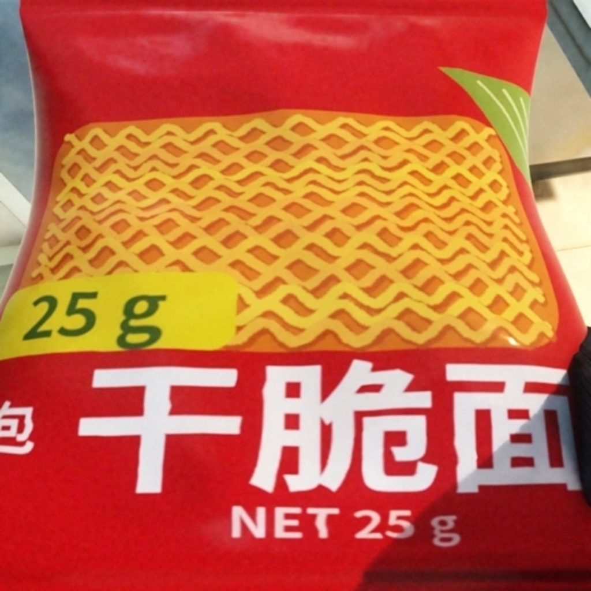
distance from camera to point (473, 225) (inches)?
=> 2.8
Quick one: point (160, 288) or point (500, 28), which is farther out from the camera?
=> point (500, 28)
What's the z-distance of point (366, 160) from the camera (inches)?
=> 2.9
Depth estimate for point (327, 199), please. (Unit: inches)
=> 2.8
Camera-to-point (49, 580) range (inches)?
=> 2.4
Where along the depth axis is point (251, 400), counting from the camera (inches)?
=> 2.5
